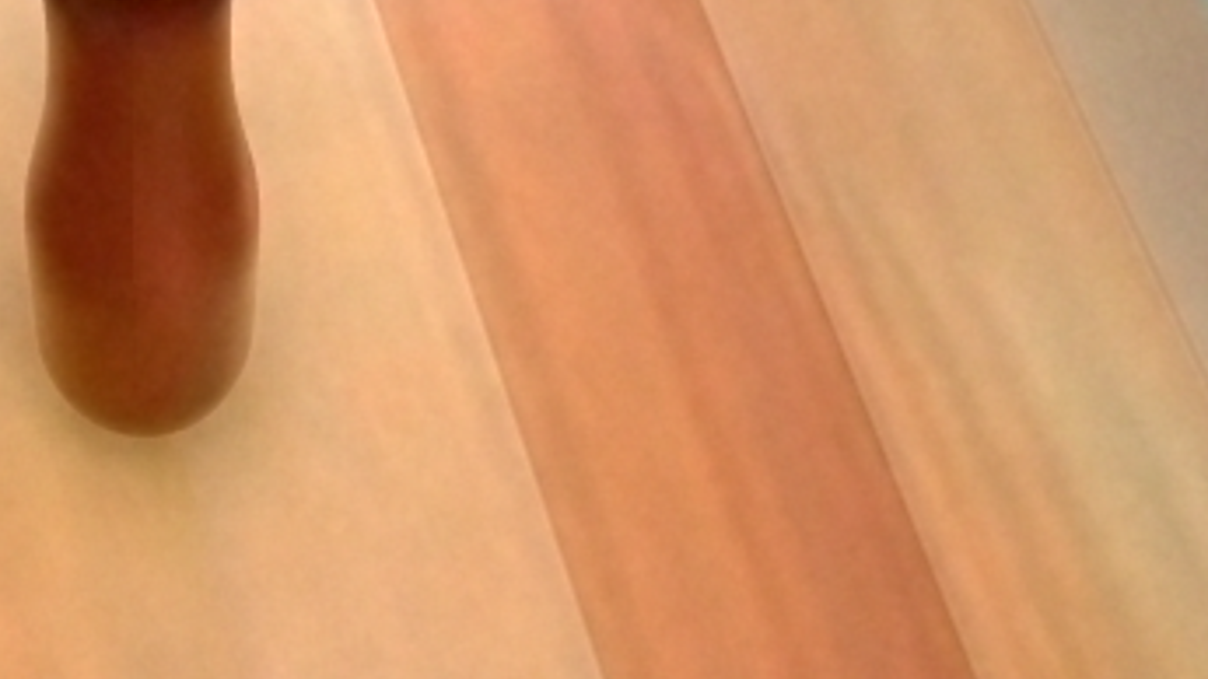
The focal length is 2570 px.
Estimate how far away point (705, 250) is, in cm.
23.2
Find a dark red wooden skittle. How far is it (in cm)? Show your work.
Location: (141, 155)
Edges: (25, 182), (259, 179)
Span in the image = sqrt((259 - 25)**2 + (182 - 179)**2) = 234 px
Actual span ~ 1.8 cm
Depth = focal length * actual span / span in the image = 2570 * 1.8 / 234 = 19.8 cm
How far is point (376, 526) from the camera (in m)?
0.219
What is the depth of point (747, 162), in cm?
23.6
